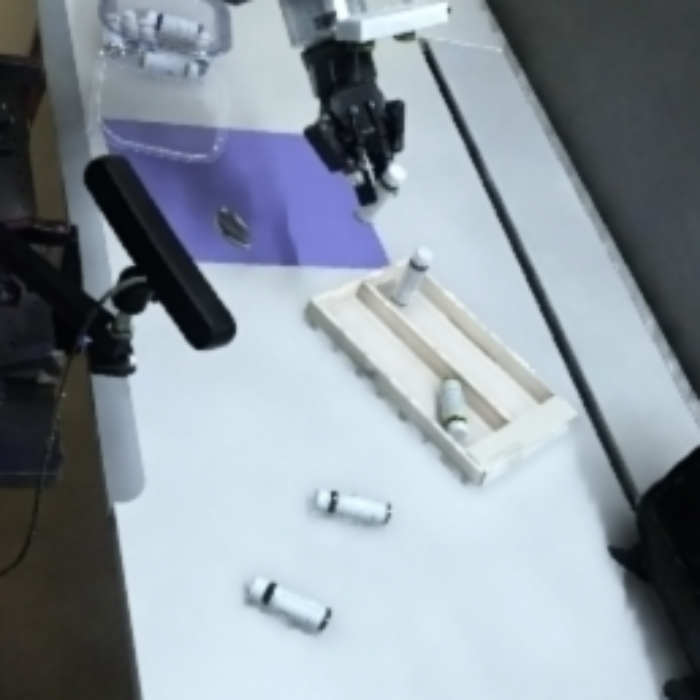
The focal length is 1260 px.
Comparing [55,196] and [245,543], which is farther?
[55,196]

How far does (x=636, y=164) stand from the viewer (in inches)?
70.24

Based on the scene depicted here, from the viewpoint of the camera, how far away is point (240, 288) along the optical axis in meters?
1.47

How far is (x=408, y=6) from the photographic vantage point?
1341 millimetres

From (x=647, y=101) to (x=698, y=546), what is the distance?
2.362ft

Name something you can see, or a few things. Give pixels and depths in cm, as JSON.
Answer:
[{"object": "light wooden tray", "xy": [451, 343], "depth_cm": 152.9}]

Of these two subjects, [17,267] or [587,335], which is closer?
[17,267]

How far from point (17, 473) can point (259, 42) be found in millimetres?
936

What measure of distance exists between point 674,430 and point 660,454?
0.178 ft

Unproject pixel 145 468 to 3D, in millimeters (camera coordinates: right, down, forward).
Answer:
(-203, 117, 1228)

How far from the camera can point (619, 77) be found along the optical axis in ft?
6.02

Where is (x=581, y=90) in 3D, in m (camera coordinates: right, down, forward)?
(0.336, -0.377, 1.917)

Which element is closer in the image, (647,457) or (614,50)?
(647,457)

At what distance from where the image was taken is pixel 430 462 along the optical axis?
1376 mm

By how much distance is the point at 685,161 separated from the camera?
5.550ft

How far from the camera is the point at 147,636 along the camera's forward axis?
109.6 centimetres

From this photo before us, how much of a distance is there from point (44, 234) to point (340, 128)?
34.5cm

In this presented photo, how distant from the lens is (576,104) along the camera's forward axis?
1926 mm
